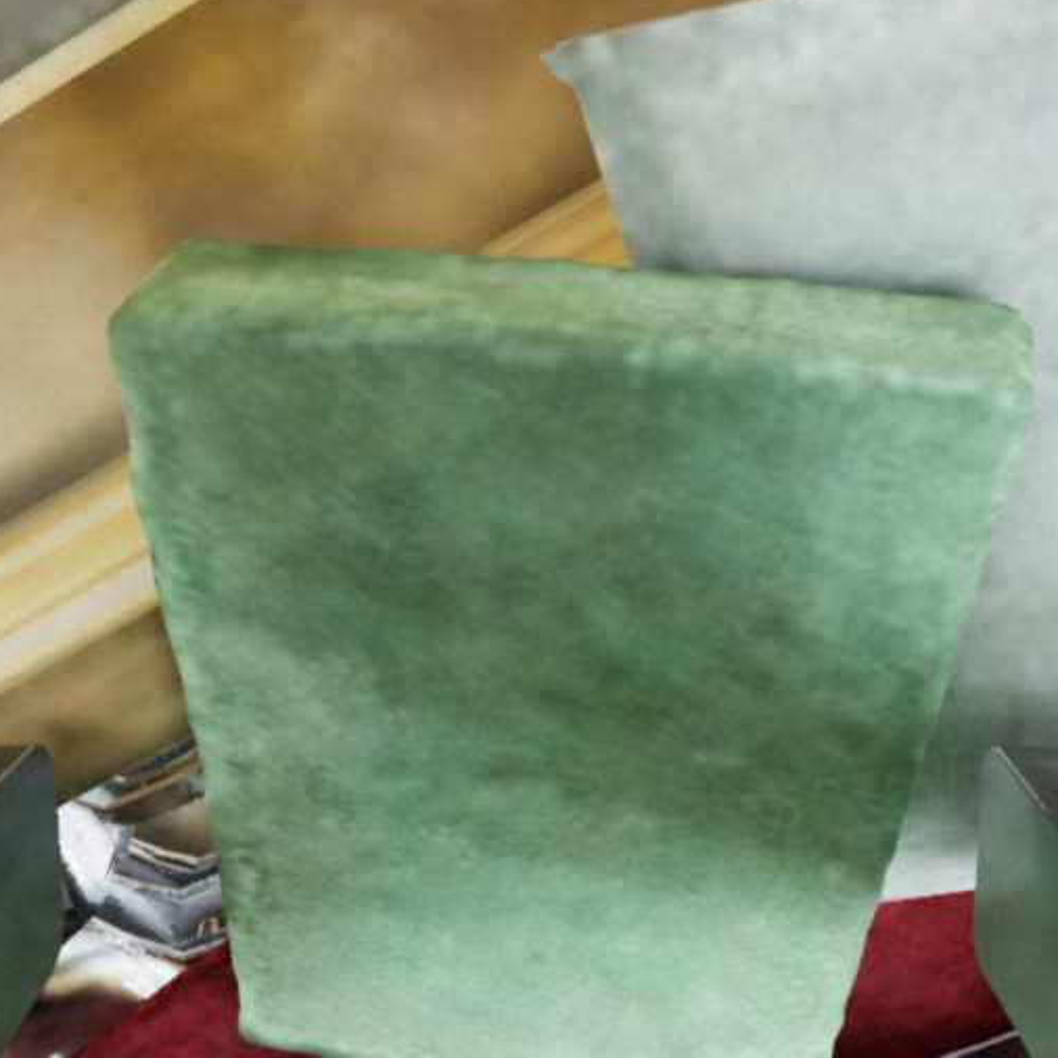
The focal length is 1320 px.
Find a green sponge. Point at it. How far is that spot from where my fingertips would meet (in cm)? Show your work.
Where the fingertips would meet: at (521, 780), depth ≈ 13.5 cm
Green sponge: at (557, 776), depth ≈ 12.0 cm
Forward = object depth − fingertip depth = 12.0 − 13.5 = -1.5 cm
Right of the fingertips ≈ 0.4 cm
Down from the fingertips ≈ -0.4 cm
Distance = √(forward² + right² + down²) = √((-1.5)² + 0.4² + (-0.4)²) = 1.6 cm
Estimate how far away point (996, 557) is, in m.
0.11
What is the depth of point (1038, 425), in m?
0.11
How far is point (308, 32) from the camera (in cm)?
17.0
